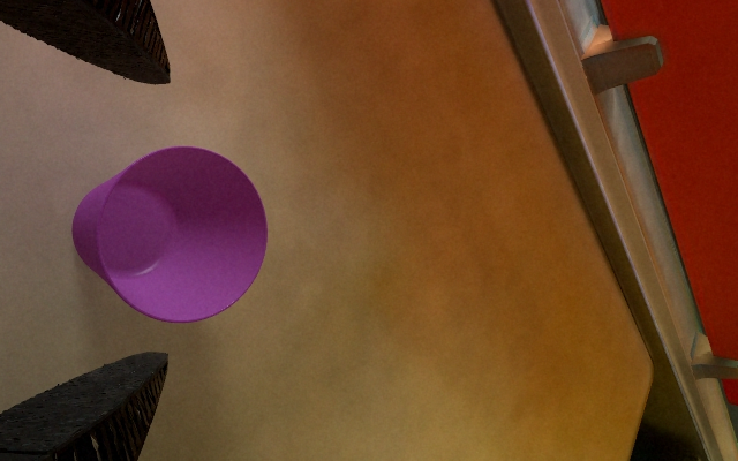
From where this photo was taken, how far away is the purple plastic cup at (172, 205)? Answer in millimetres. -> 304
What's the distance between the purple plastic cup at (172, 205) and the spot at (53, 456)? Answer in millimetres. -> 207
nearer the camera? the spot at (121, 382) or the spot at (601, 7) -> spot at (121, 382)
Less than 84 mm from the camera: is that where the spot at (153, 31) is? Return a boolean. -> false
